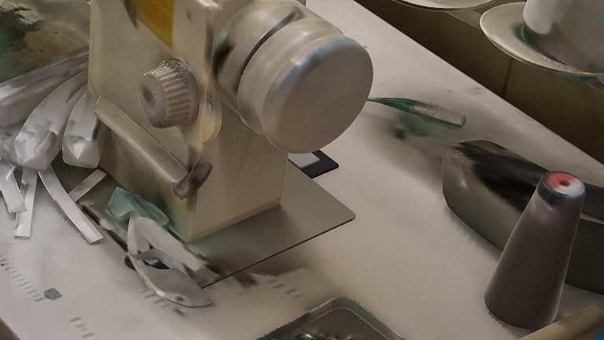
- How far is it from the spot at (224, 51) over to the sewing machine reverse bar at (171, 174) (millimeters)? Just the number.
= 102
- Distance of the spot at (138, 168) from the lens (millimeters)? Just the number.
= 1049
- Tell me the distance between the spot at (208, 190) and the sewing machine handwheel at (296, 70). Give it in millimeters. Just the number.
= 155
